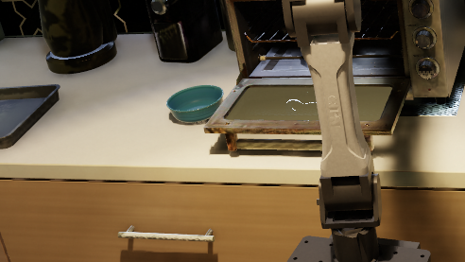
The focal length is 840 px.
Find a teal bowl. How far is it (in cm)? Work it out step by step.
Position in the image: (207, 96)
Edges: (170, 110), (223, 97)
Apparent span = sqrt((223 - 170)^2 + (110 - 97)^2) = 55 px
Real span ≈ 10.6 cm
Depth = focal length * real span / apparent span = 840 * 10.6 / 55 = 161.9 cm
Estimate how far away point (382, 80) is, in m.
1.586
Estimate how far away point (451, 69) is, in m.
1.615
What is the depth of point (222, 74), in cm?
189.4
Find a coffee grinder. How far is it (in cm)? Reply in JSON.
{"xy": [181, 41], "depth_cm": 194.6}
